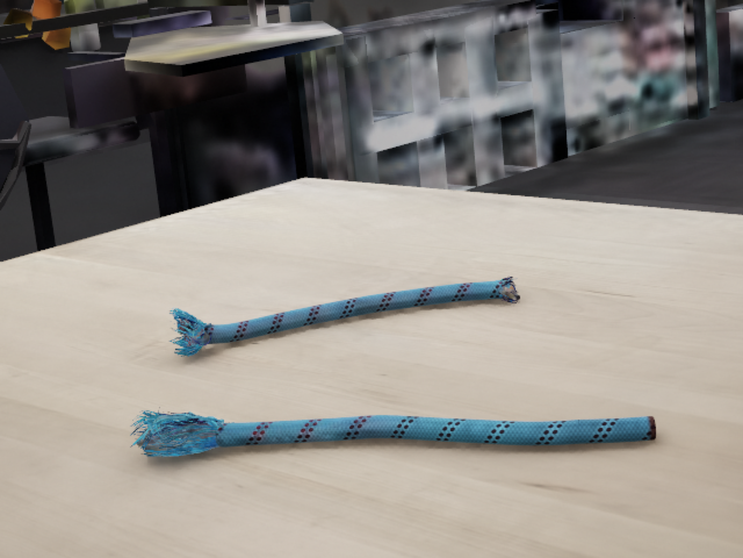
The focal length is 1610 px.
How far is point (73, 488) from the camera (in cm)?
83.1
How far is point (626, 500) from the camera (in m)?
0.747
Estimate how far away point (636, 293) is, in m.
1.088
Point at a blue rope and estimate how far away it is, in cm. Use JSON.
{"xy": [175, 429], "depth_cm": 85.3}
